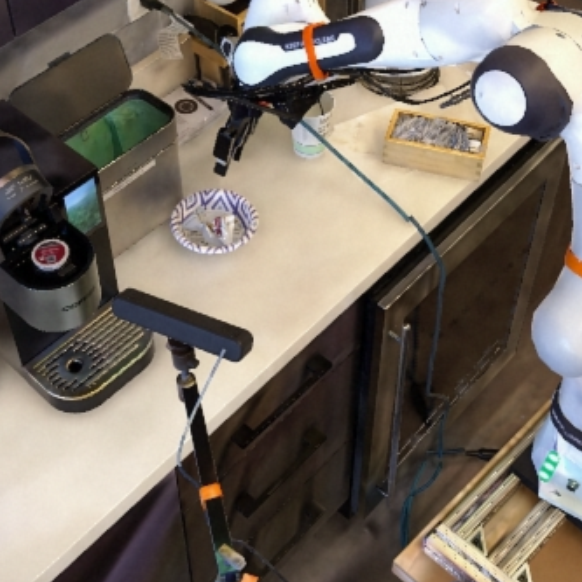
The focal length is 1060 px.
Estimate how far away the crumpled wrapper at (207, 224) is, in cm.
189.4
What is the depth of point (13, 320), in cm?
155.9
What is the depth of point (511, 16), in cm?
126.5
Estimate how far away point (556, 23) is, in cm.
126.0
